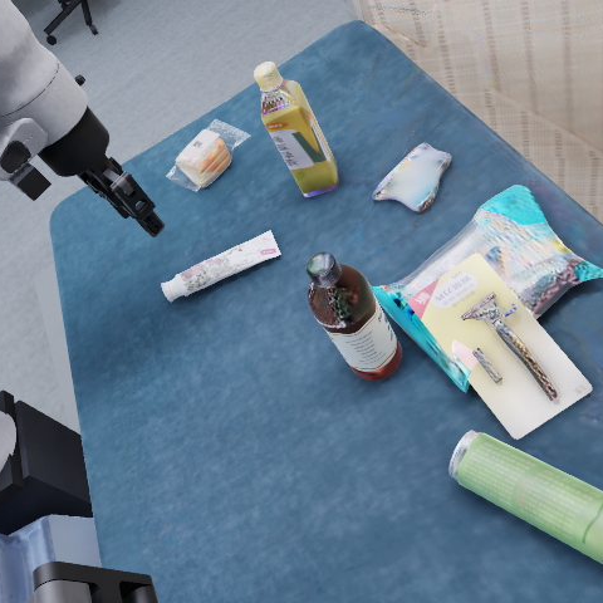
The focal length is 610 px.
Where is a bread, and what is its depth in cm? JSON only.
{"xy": [200, 158], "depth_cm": 100.0}
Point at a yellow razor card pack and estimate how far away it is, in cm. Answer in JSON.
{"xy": [469, 303], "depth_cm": 65.5}
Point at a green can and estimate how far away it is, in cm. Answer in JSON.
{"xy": [476, 464], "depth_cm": 55.7}
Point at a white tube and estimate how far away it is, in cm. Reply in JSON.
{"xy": [200, 273], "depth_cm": 87.9}
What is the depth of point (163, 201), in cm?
106.8
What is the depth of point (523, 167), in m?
0.787
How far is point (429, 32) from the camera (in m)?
1.176
